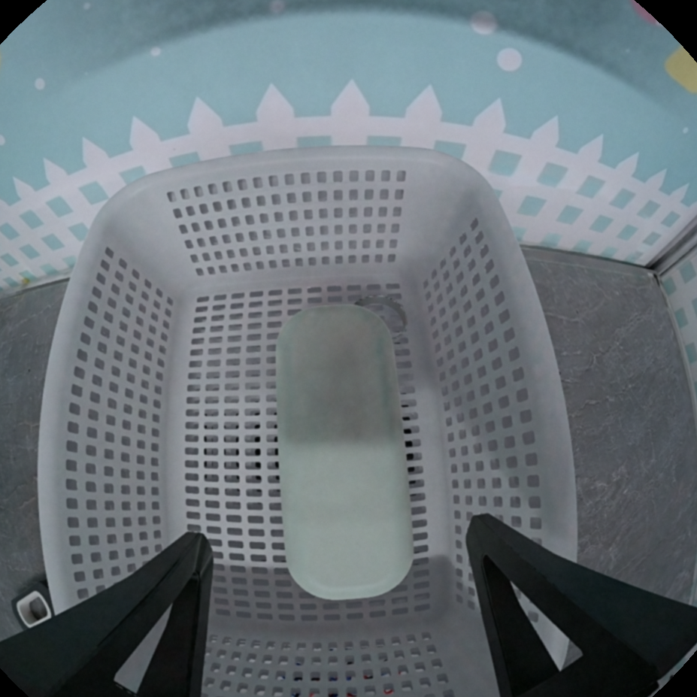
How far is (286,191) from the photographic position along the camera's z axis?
7.52 inches

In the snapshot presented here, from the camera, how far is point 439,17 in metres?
0.12

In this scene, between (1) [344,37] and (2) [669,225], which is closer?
(1) [344,37]

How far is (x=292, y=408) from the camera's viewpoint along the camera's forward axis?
0.573ft

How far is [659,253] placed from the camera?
31.9cm

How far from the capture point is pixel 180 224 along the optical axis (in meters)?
0.20

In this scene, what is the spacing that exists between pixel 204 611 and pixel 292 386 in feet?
0.42

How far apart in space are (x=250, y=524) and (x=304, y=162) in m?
0.24

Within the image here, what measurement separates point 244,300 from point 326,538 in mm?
187

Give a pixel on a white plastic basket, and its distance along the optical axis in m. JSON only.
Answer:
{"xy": [135, 208], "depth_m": 0.175}

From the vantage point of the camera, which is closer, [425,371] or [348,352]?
[348,352]

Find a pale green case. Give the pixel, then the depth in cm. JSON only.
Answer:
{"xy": [343, 345], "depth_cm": 18.8}

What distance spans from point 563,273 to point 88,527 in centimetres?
48.4

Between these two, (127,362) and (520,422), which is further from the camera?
(127,362)

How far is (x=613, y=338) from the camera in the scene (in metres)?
0.28

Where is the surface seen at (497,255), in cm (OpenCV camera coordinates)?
(8.0, -5.1, 15.4)

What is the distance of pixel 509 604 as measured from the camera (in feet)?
0.21

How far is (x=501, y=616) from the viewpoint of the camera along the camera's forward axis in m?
0.06

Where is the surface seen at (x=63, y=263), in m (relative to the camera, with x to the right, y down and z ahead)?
(-0.411, -0.127, 0.318)
